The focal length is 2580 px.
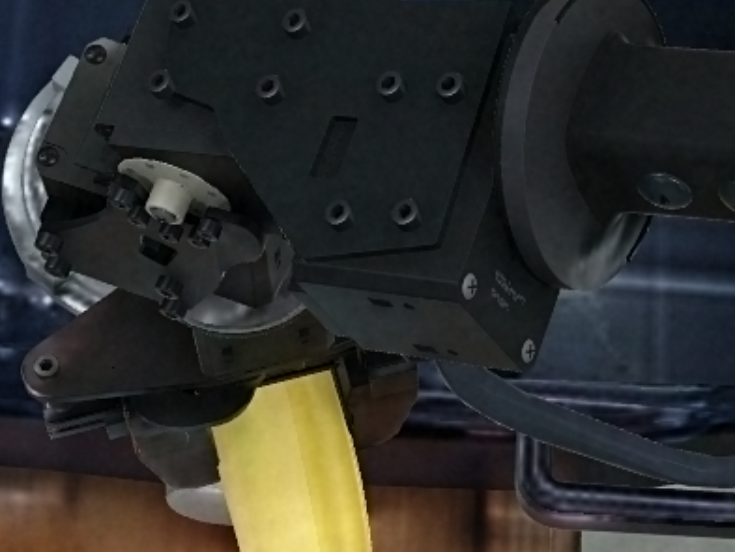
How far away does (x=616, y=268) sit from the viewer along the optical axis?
0.41 metres

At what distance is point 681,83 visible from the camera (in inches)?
15.39

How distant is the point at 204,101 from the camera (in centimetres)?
42.2

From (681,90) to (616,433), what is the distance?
0.239 ft

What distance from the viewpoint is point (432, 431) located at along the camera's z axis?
0.65m

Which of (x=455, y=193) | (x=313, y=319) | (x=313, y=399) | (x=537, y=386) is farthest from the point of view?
(x=537, y=386)

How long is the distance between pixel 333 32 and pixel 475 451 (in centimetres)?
26.1

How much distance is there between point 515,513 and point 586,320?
0.181ft

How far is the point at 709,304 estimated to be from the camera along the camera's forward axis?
2.283ft

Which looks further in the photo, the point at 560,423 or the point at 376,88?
the point at 560,423

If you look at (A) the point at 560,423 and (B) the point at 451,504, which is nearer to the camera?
(A) the point at 560,423

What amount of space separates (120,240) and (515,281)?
96 millimetres

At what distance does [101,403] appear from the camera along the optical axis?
55.7 centimetres

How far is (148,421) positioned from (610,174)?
179 millimetres

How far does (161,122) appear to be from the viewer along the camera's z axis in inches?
16.88

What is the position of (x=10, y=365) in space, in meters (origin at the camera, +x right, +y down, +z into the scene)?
(-0.089, 0.022, 0.648)

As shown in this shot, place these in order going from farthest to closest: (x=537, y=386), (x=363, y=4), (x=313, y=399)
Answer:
(x=537, y=386), (x=313, y=399), (x=363, y=4)

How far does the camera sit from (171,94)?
1.398ft

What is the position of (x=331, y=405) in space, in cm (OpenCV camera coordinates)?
(-0.8, 2.9, 58.5)

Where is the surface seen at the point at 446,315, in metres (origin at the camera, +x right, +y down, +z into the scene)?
(0.012, 0.006, 0.391)

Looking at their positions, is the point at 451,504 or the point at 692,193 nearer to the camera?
the point at 692,193

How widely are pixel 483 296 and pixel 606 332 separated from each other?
0.30 meters

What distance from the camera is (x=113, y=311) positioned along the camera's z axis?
1.793 feet
